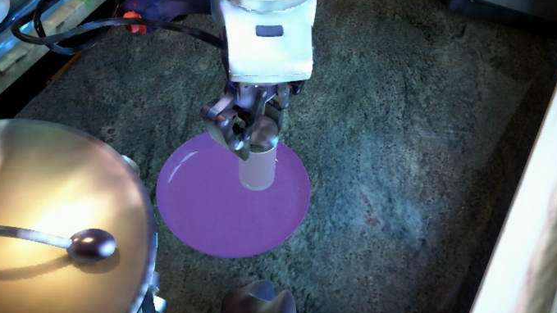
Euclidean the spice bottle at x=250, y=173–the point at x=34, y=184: 0.35 meters.
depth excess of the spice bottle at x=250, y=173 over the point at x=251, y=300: 0.13 meters.
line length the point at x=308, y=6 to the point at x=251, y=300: 0.26 meters.
